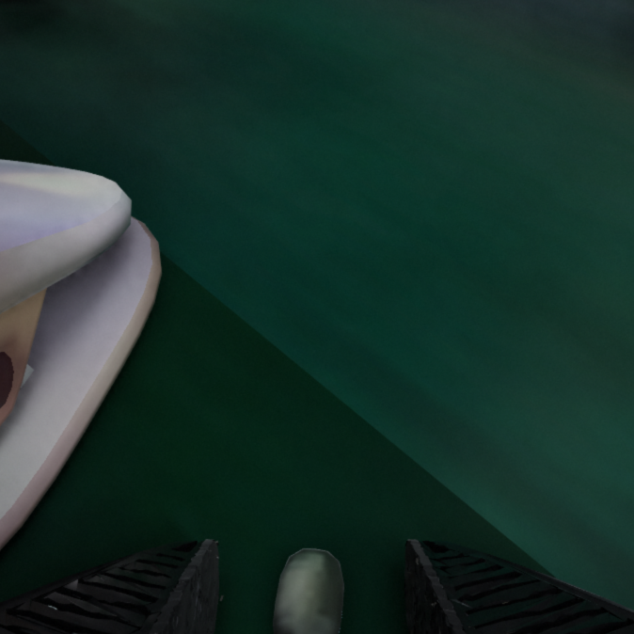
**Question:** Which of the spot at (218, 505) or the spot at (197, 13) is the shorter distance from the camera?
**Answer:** the spot at (218, 505)

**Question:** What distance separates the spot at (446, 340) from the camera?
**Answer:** ~173mm

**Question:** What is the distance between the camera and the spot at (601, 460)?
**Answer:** ~150mm

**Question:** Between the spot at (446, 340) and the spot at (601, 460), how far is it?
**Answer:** ~40mm

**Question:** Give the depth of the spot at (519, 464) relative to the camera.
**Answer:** ~149mm

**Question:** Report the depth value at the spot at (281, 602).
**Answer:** ~124mm

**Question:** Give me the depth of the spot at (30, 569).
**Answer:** ~133mm

